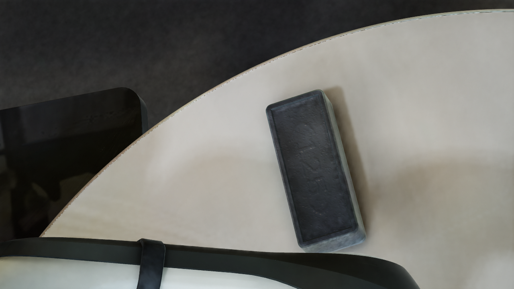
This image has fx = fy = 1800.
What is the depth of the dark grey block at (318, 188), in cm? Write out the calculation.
Real span ≈ 13.1 cm
Edge pixels: (294, 96), (335, 251)
Span in pixels = √((335 - 294)² + (251 - 96)²) = 160 px
Depth = focal length × real span / span in pixels = 1800 × 13.1 / 160 = 147.4 cm
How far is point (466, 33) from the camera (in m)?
1.467
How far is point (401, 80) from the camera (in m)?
1.469
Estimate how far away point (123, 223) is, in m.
1.495
